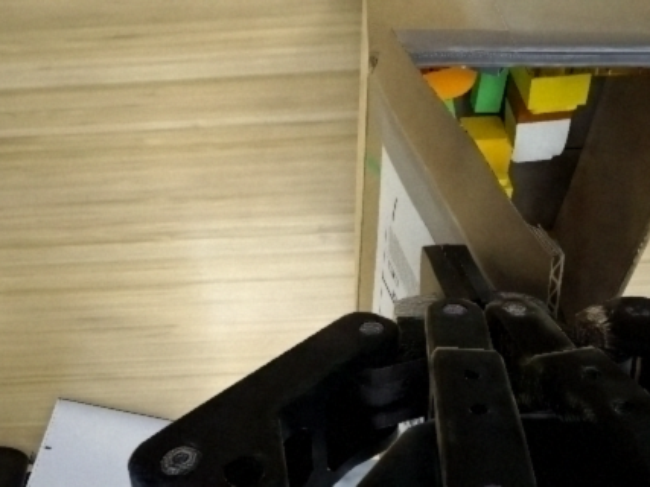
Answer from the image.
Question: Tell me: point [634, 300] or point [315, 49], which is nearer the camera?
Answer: point [634, 300]

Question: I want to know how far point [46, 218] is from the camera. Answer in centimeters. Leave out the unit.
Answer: 45.8

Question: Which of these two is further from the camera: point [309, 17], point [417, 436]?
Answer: point [309, 17]

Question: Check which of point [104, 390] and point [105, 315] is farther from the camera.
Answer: point [104, 390]

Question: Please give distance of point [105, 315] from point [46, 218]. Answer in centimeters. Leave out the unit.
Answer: 11.7

